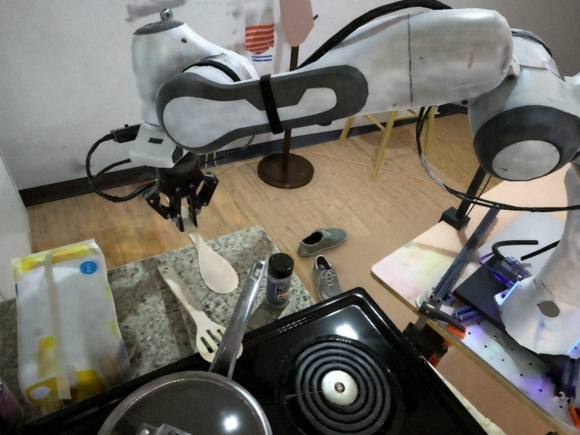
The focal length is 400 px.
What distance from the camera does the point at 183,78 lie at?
472 mm

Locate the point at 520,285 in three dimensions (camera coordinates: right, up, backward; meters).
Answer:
(0.481, -0.142, -0.844)

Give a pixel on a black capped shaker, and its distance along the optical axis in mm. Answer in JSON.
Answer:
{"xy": [276, 290], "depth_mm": 717}

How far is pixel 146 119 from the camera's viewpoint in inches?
23.56

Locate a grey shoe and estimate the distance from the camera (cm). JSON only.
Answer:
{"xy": [320, 239], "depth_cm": 207.0}

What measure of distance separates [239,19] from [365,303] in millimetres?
1851

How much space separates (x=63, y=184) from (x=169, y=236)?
64.8 cm

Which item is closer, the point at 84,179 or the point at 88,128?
the point at 88,128

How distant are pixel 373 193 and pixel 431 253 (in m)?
1.467

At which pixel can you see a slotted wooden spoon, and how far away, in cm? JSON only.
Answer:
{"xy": [175, 278], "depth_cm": 75.7}

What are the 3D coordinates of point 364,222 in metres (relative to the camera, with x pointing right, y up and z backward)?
(0.422, -0.028, -2.299)

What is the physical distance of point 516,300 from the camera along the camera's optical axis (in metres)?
0.844

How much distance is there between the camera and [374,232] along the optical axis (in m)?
2.239

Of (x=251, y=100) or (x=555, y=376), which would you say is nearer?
(x=251, y=100)

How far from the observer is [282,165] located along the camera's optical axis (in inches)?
97.98

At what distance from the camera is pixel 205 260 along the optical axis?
0.711m

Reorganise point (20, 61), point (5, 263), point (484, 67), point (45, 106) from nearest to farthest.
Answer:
point (484, 67), point (5, 263), point (20, 61), point (45, 106)

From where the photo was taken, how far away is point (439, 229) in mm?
1152

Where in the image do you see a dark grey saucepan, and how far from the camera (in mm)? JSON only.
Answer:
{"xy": [227, 357], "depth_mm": 497}

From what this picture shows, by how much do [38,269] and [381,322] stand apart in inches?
23.18

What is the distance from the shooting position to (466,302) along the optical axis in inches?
35.99
